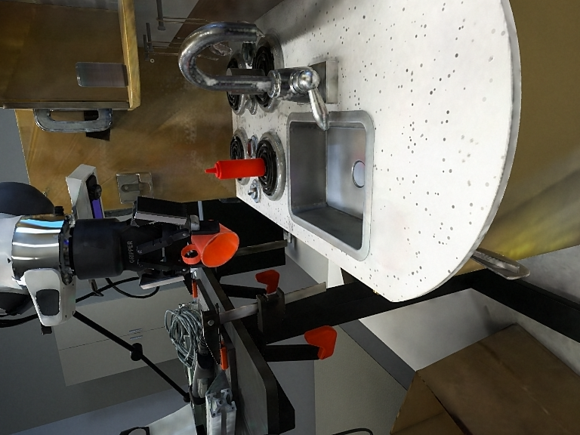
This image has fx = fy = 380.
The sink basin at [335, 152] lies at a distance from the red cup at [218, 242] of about 251 mm.
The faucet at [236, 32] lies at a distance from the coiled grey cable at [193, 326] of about 581 mm.
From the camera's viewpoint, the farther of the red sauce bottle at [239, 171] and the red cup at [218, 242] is the red sauce bottle.
